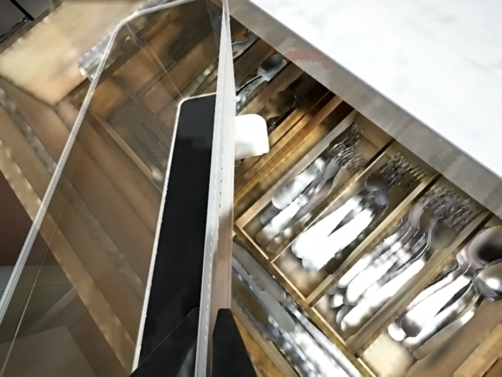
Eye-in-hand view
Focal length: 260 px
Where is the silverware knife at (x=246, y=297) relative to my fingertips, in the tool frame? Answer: 0.8 cm right; 14.9 cm down; 20.8 cm forward.
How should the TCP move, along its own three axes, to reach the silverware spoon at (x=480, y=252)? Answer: 27.9 cm right; 8.2 cm down; 20.0 cm forward.
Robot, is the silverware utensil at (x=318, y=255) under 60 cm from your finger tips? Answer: Yes.
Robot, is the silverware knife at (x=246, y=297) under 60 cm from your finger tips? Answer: Yes.
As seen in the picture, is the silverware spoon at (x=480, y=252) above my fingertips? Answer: Yes.
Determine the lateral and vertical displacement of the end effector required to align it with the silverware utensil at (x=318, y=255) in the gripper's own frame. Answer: 10.0 cm right; 10.1 cm down.
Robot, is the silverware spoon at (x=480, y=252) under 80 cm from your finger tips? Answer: Yes.
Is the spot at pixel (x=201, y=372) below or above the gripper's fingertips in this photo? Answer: Below.
